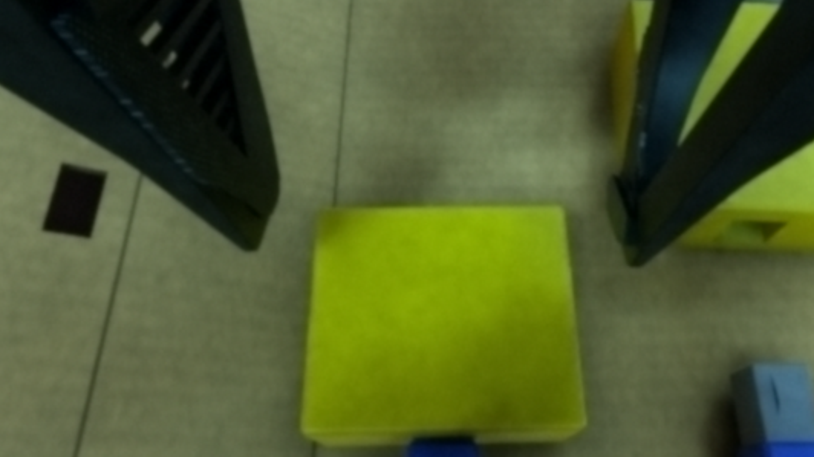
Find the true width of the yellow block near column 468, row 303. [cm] 6.1 cm.
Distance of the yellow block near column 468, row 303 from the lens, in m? 0.129 m.
